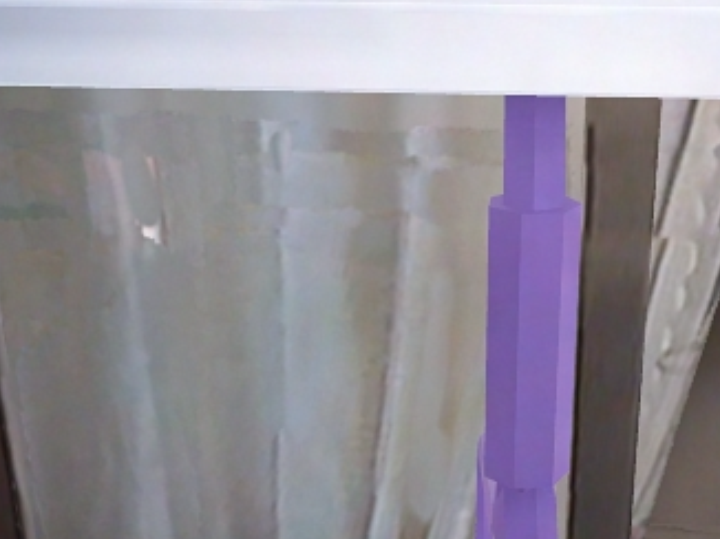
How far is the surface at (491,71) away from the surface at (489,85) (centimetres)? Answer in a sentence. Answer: The actual distance between the surface at (491,71) and the surface at (489,85) is close to 0.1 centimetres.
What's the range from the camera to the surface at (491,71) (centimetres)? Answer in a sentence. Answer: The surface at (491,71) lies at roughly 7.7 centimetres from the camera.
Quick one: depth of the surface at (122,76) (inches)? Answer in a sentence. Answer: Seen from the camera, the surface at (122,76) lies at a depth of 3.2 inches.
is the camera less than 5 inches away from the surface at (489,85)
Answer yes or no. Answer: Yes.
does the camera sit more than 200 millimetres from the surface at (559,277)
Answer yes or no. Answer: No.
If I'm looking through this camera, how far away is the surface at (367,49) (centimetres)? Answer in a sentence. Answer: The camera sees the surface at (367,49) at a depth of 7.8 centimetres.
